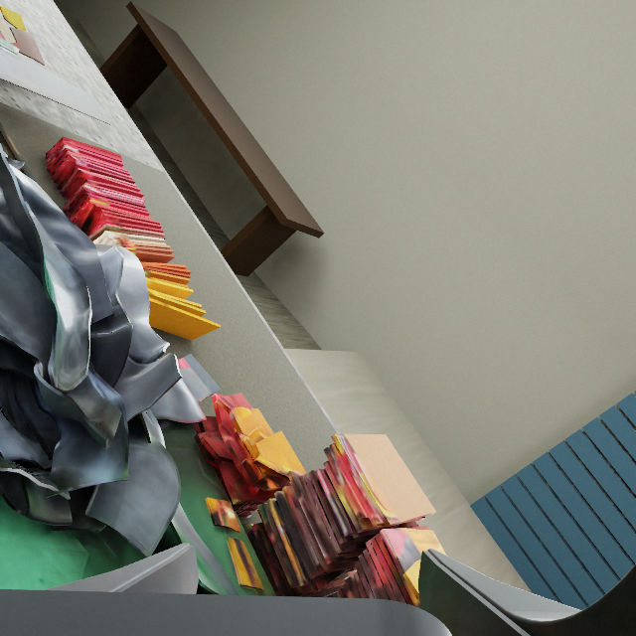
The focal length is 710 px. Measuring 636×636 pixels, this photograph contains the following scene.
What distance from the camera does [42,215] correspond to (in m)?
0.539

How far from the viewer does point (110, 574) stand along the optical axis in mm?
114

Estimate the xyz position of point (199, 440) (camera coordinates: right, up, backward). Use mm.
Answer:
(-94, -97, -562)

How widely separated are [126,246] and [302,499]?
33.3 centimetres

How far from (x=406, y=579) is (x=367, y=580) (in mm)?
45

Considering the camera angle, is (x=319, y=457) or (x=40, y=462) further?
(x=319, y=457)

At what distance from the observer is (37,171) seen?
75.3cm

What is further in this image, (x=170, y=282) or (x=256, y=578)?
(x=170, y=282)

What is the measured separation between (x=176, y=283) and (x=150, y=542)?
15.15 inches

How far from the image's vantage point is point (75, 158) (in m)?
0.750

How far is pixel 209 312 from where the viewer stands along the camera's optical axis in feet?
2.760

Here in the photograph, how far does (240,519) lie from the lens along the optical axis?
0.618 metres

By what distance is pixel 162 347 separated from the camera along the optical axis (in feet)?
1.501

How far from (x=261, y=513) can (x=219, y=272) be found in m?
0.473

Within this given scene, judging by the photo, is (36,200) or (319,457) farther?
(319,457)

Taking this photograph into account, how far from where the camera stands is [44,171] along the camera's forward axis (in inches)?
30.10

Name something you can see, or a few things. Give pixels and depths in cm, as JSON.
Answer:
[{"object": "saw blade", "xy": [49, 85], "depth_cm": 80.9}, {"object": "grey strip", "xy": [77, 347], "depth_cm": 43.9}]

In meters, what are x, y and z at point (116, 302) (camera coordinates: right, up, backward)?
(-0.134, 0.010, -0.475)
